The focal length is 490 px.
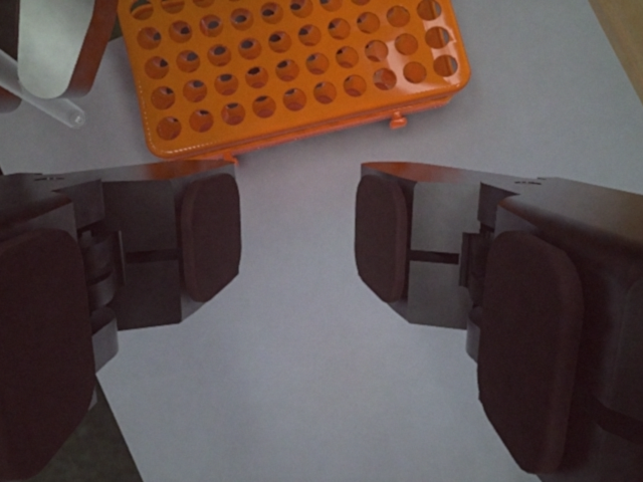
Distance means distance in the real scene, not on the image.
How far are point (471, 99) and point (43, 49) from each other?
12.15 inches

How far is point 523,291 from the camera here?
0.202 feet

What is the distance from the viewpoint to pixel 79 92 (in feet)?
0.775

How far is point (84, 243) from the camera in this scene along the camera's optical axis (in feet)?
0.303

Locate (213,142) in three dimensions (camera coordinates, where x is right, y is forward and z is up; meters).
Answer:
(-0.075, 0.342, 0.069)

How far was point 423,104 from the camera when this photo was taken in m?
0.376

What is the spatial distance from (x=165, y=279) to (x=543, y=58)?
0.403 meters

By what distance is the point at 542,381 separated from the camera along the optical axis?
5.7cm

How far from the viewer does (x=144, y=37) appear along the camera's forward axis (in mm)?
377

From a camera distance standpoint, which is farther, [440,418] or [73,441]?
[73,441]

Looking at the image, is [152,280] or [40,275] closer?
[40,275]

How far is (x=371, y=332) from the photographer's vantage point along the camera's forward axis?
38.0cm

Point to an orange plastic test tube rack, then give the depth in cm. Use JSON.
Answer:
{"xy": [397, 57], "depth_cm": 35.1}

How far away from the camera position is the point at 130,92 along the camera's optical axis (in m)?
0.387

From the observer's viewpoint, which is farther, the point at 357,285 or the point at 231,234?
the point at 357,285

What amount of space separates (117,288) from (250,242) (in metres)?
0.277

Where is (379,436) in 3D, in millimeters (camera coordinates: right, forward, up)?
(44, 374, -150)

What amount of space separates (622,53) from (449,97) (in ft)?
0.598
